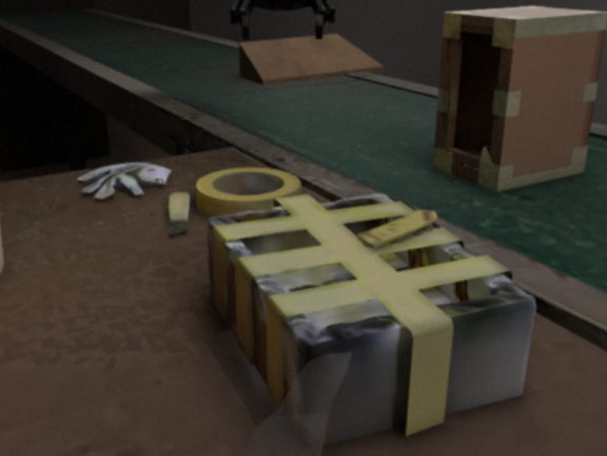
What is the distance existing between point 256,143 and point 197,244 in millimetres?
333

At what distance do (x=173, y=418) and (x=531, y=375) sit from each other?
23.0cm

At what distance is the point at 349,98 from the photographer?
4.068 ft

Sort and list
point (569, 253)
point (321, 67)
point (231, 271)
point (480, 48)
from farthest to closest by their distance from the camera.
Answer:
1. point (321, 67)
2. point (480, 48)
3. point (569, 253)
4. point (231, 271)

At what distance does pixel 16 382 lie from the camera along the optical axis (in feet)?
1.437

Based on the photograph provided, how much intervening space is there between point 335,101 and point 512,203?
1.784 ft

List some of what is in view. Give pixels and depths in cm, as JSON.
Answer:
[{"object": "brown box", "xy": [531, 59], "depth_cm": 72.7}, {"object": "white glove", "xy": [132, 174], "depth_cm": 79.2}, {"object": "utility knife", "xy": [179, 198], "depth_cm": 73.2}, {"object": "wrapped block", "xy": [421, 337], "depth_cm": 37.1}]

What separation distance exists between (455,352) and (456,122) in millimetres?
486

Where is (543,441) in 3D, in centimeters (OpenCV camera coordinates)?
(13.4, 12.0, 39.5)

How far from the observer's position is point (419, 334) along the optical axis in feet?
1.219

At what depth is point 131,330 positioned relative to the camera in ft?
1.638

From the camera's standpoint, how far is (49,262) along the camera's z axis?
0.605 meters

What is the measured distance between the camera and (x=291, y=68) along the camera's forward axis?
1418 millimetres

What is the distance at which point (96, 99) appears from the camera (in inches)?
59.92

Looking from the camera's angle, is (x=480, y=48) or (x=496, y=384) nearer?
(x=496, y=384)

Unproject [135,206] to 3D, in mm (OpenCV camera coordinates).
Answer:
(-181, -23, 737)

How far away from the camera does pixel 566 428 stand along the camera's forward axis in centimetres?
40.7

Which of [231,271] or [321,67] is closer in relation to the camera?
[231,271]
